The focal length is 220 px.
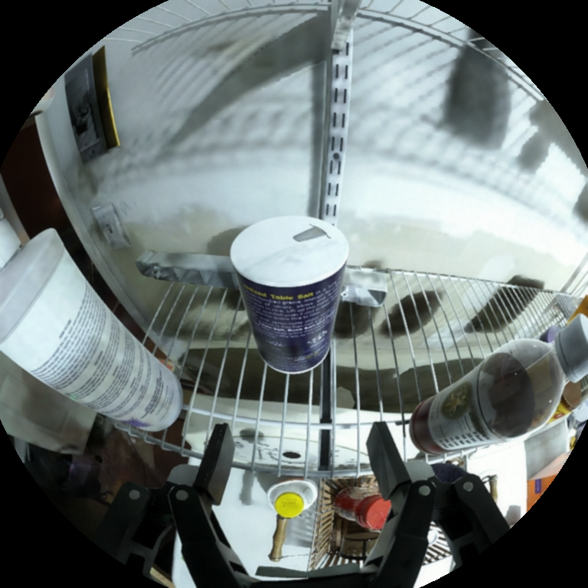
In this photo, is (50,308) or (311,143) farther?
(311,143)

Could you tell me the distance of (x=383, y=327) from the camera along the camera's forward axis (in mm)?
519

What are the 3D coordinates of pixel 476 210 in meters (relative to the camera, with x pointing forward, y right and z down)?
(0.260, 0.305, -0.139)

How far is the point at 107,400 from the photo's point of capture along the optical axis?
0.104 meters

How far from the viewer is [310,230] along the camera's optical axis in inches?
6.45

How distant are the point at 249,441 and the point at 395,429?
28.4 centimetres

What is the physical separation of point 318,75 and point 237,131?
124mm

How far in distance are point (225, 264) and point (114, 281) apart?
420 mm

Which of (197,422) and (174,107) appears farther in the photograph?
(197,422)

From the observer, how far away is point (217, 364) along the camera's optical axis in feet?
2.561

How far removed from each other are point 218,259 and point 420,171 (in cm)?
31.8

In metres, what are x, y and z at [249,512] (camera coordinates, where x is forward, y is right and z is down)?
(0.300, -0.096, 0.471)

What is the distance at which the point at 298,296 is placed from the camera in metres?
0.134

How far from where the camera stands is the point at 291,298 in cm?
13.5

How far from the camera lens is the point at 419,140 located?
8.08 inches

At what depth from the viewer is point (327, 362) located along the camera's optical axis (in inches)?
9.93

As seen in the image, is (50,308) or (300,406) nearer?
(50,308)

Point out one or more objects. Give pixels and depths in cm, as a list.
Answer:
- white large spray bottle (72, 343): 7.6 cm
- dark blue cylindrical container (311, 251): 14.6 cm
- long grey bar (204, 273): 30.9 cm
